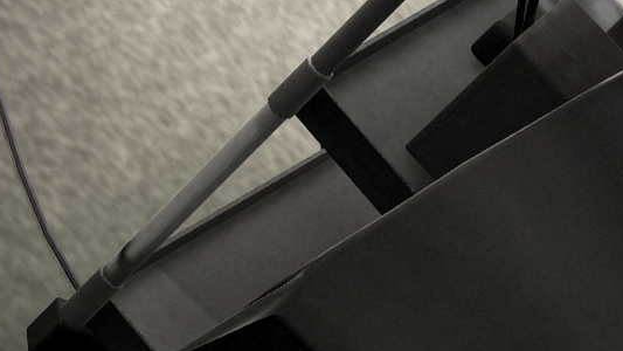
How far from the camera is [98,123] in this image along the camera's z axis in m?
3.400

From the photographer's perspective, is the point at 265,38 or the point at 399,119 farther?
the point at 265,38

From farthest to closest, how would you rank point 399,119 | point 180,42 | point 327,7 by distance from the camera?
point 327,7 → point 180,42 → point 399,119

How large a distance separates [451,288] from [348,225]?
1180 millimetres

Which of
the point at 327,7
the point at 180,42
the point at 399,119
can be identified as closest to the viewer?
the point at 399,119

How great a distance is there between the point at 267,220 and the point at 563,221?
0.953m

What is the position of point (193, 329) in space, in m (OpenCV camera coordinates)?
(-0.122, 0.158, 3.124)

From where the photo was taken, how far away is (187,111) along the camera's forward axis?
11.547ft

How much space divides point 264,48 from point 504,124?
88.9cm

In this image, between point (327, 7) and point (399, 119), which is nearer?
point (399, 119)

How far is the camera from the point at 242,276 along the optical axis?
3.230m

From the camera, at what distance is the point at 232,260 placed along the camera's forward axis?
323.6 cm

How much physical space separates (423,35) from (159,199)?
1.529ft

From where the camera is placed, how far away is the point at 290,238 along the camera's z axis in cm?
332.6

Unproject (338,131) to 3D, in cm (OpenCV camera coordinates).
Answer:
(2.5, -4.1, 281.3)

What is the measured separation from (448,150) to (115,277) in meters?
0.356

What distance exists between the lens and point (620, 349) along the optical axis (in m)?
2.323

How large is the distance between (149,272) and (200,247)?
9.7cm

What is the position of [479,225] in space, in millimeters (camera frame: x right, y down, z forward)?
(129, 38, 2309)

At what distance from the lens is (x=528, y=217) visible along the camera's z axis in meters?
2.367

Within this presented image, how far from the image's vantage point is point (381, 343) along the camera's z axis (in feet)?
6.981

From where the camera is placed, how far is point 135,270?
9.744 ft
